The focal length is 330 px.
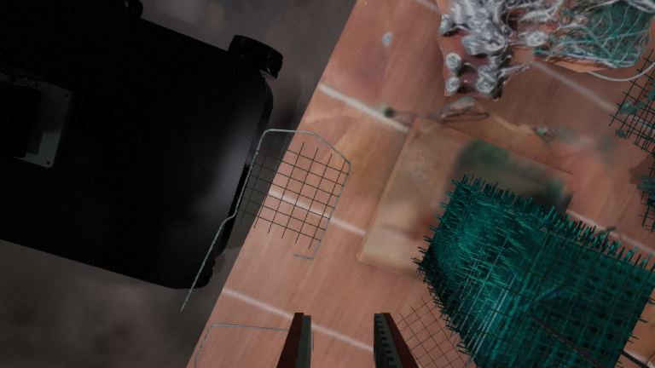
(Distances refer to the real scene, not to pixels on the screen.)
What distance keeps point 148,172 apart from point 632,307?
79.0 centimetres

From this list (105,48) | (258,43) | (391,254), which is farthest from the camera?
(258,43)

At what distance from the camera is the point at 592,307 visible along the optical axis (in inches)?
7.74

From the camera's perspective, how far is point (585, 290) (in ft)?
0.64

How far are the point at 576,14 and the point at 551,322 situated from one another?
9.89 inches

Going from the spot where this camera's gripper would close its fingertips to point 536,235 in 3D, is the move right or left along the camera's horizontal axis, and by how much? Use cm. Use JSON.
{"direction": "right", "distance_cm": 11.5}

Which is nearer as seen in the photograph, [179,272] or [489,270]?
[489,270]

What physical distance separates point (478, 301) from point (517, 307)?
2.8cm

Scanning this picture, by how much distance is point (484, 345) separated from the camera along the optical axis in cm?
19.8

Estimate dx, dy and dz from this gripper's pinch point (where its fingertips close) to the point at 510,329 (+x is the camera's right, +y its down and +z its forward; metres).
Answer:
(0.102, 0.022, 0.056)

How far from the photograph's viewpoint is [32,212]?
71.9cm

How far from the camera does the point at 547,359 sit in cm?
19.9

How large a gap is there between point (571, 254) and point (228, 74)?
2.263 ft

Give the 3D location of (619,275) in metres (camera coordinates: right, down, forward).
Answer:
(0.173, 0.054, 0.195)

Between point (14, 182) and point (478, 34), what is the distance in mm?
918

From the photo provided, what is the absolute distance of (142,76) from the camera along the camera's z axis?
2.292 feet

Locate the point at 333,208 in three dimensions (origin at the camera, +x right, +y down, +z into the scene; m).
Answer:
(0.005, 0.024, 0.325)

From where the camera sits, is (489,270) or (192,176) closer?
(489,270)

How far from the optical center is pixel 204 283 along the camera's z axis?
0.96 m

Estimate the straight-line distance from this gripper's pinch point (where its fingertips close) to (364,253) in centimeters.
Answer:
18.7

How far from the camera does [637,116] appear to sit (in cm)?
34.0

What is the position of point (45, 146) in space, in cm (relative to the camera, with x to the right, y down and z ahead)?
(-59.1, -7.8, 68.9)

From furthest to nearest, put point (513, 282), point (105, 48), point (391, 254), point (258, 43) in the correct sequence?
point (258, 43), point (105, 48), point (391, 254), point (513, 282)

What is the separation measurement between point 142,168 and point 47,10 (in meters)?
0.36

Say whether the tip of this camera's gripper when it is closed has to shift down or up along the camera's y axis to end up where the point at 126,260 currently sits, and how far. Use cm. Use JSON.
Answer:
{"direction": "down", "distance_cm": 11.0}

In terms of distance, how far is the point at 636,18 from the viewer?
29.0cm

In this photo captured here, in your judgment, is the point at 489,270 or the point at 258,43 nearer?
the point at 489,270
